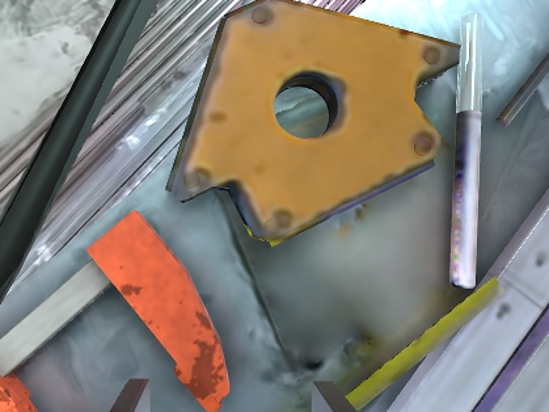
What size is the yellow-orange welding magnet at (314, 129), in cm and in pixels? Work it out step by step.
Real size ≈ 11.0 cm
Opposite edges: (196, 92), (433, 167)
Size in the image = √((433 − 196)² + (167 − 92)²) = 249 px
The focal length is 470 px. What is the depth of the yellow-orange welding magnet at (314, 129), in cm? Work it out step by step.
Distance from the camera = focal length × real size / size in the image = 470 × 11.0 / 249 = 20.8 cm
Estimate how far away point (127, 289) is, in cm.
19.8
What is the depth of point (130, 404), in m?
0.128
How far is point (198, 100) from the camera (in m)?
0.206
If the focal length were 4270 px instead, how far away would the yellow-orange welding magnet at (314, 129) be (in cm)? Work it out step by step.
Distance from the camera = focal length × real size / size in the image = 4270 × 11.0 / 249 = 188.6 cm
